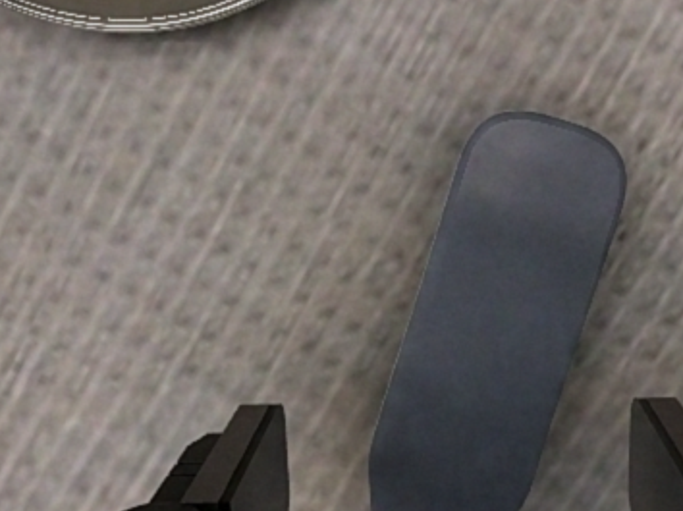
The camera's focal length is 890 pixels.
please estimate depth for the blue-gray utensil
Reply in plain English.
The blue-gray utensil appears at a camera distance of 0.205 m.
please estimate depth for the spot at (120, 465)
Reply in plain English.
The spot at (120, 465) appears at a camera distance of 0.239 m.
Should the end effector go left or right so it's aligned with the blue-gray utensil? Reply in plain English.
Relative to my fingers, the blue-gray utensil is on my right.
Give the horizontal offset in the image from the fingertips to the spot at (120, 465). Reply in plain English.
The side offset from the fingertips to the spot at (120, 465) works out to 0.090 m to the left.
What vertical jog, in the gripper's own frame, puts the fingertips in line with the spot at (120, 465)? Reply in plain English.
In tool coordinates, the vertical delta from the gripper's pointing axis to the spot at (120, 465) is 0.041 m down.
